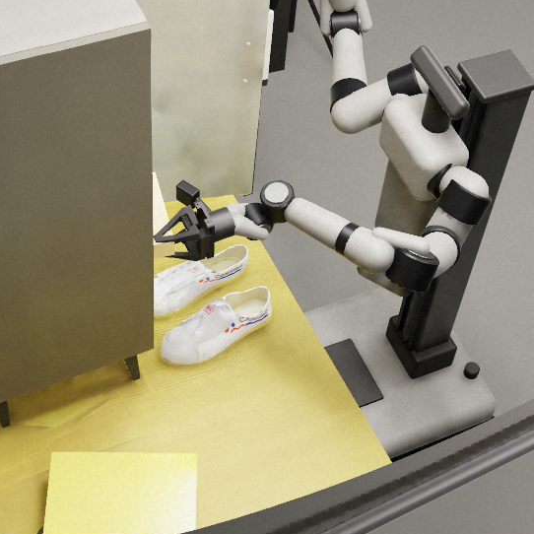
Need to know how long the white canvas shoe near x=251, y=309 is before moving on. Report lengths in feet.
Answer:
approx. 0.9 feet
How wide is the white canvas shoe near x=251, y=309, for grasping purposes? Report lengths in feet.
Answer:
approx. 0.3 feet
